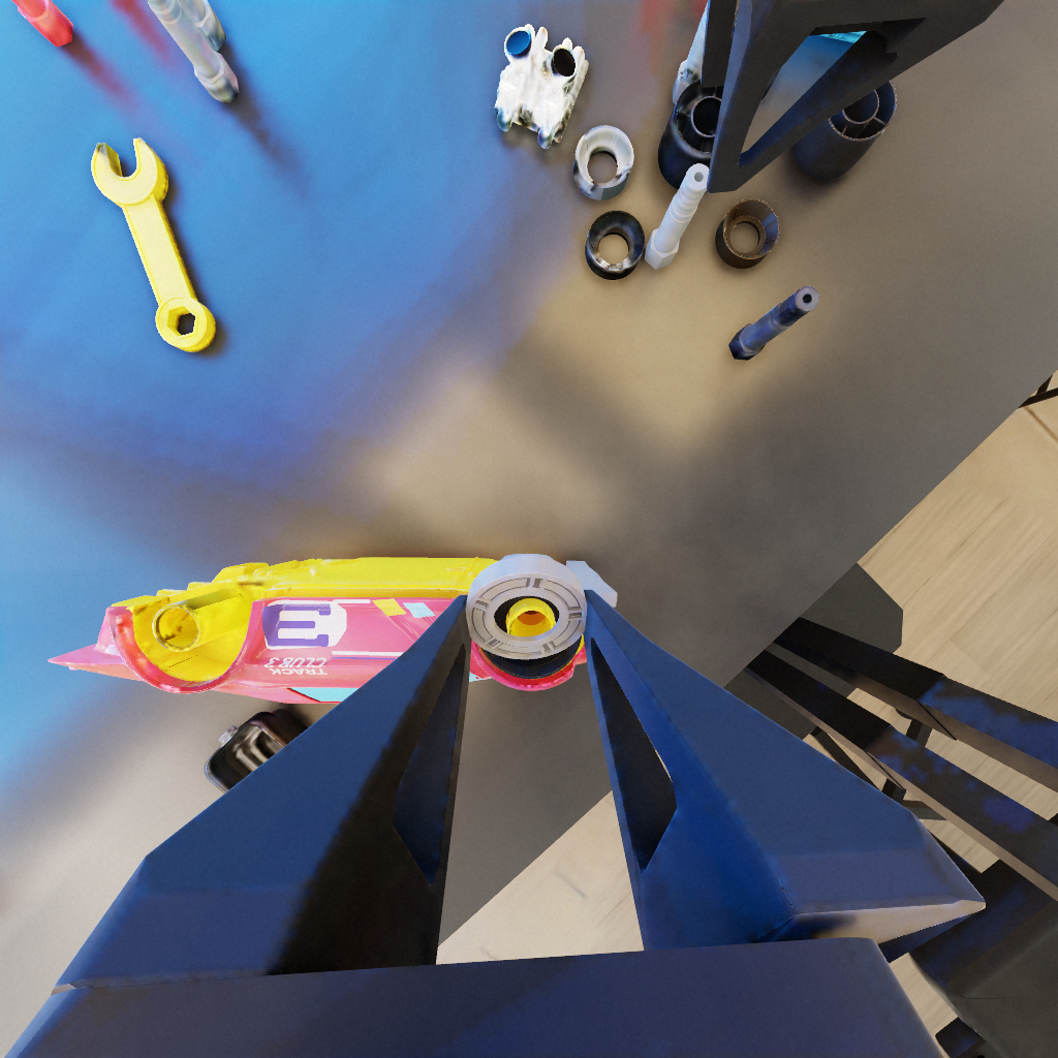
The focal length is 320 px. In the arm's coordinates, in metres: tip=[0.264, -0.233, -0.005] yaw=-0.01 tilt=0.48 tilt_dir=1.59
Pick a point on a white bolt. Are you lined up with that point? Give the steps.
White bolt: at (695, 182)
Spot straight below the gripper: (526, 584)
Gap right in the picture ≈ 0.097 m
Gap up in the picture ≈ 0.202 m
Picture right, in the arm's axes = (cos(yaw), sin(yaw)) = (cos(-0.01), sin(-0.01)) = (1.000, -0.010)
Picture up, in the arm's axes = (-sin(yaw), cos(yaw)) = (0.010, 1.000)
Move = gap right × picture right + gap up × picture up = 0.097 × (1.000, -0.010) + 0.202 × (0.010, 1.000) = (0.099, 0.201) m
Target = tip + move = (0.264, -0.233) + (0.099, 0.201) = (0.363, -0.032) m
Distance to move = √(0.099² + 0.201²) = 0.224 m
Lined up (within 0.02 m)? 0.224 ≥ 0.02, so no
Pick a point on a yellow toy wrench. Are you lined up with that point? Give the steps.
Yellow toy wrench: at (177, 285)
Spot straight below the gripper: (526, 584)
Gap right in the picture ≈ -0.229 m
Gap up in the picture ≈ 0.190 m
Picture right, in the arm's axes = (cos(yaw), sin(yaw)) = (cos(-0.01), sin(-0.01)) = (1.000, -0.010)
Picture up, in the arm's axes = (-sin(yaw), cos(yaw)) = (0.010, 1.000)
Move = gap right × picture right + gap up × picture up = -0.229 × (1.000, -0.010) + 0.190 × (0.010, 1.000) = (-0.227, 0.192) m
Target = tip + move = (0.264, -0.233) + (-0.227, 0.192) = (0.037, -0.041) m
Distance to move = √((-0.227)² + 0.192²) = 0.297 m
Lined up (within 0.02 m)? 0.297 ≥ 0.02, so no
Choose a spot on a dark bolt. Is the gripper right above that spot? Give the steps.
Dark bolt: at (753, 344)
Spot straight below the gripper: (526, 584)
Gap right in the picture ≈ 0.154 m
Gap up in the picture ≈ 0.135 m
Picture right, in the arm's axes = (cos(yaw), sin(yaw)) = (cos(-0.01), sin(-0.01)) = (1.000, -0.010)
Picture up, in the arm's axes = (-sin(yaw), cos(yaw)) = (0.010, 1.000)
Move = gap right × picture right + gap up × picture up = 0.154 × (1.000, -0.010) + 0.135 × (0.010, 1.000) = (0.155, 0.133) m
Target = tip + move = (0.264, -0.233) + (0.155, 0.133) = (0.419, -0.100) m
Distance to move = √(0.155² + 0.133²) = 0.204 m
Lined up (within 0.02 m)? 0.204 ≥ 0.02, so no
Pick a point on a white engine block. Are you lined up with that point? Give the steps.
White engine block: at (555, 74)
Spot straight below the gripper: (526, 584)
Gap right in the picture ≈ 0.028 m
Gap up in the picture ≈ 0.295 m
Picture right, in the arm's axes = (cos(yaw), sin(yaw)) = (cos(-0.01), sin(-0.01)) = (1.000, -0.010)
Picture up, in the arm's axes = (-sin(yaw), cos(yaw)) = (0.010, 1.000)
Move = gap right × picture right + gap up × picture up = 0.028 × (1.000, -0.010) + 0.295 × (0.010, 1.000) = (0.031, 0.295) m
Target = tip + move = (0.264, -0.233) + (0.031, 0.295) = (0.295, 0.062) m
Distance to move = √(0.031² + 0.295²) = 0.297 m
Lined up (within 0.02 m)? 0.297 ≥ 0.02, so no
